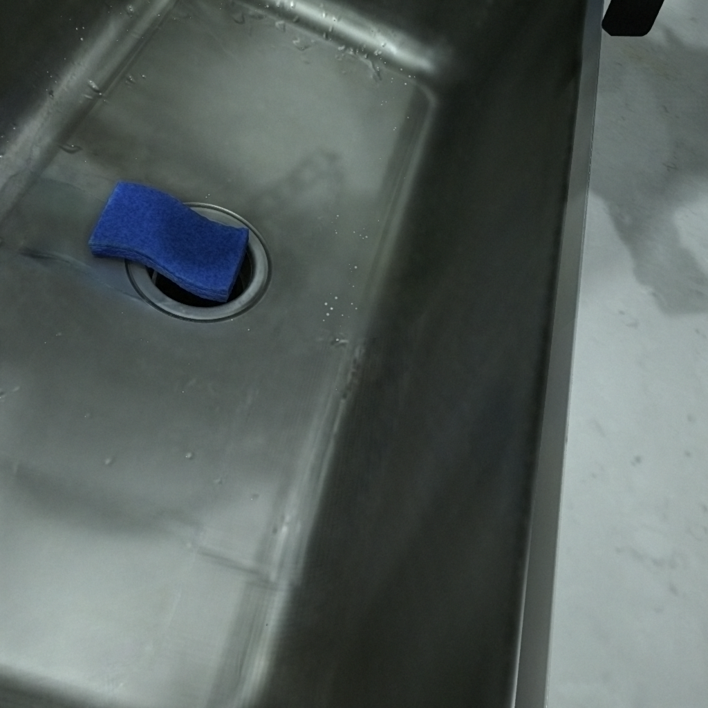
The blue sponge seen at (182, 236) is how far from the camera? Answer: ~0.49 m.
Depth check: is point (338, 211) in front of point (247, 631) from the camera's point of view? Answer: No.
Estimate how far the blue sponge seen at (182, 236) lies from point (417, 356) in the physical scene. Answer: ~0.21 m.
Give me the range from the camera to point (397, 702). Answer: ~0.27 m.
